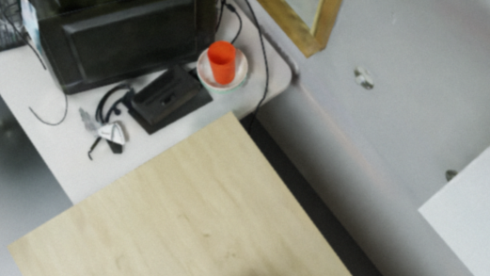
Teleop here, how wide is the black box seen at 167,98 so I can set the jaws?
The estimated width of the black box seen at 167,98 is 0.4 ft.

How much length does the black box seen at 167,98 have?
The span of the black box seen at 167,98 along its longest direction is 0.6 ft.

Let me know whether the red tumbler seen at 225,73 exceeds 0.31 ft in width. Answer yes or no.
no

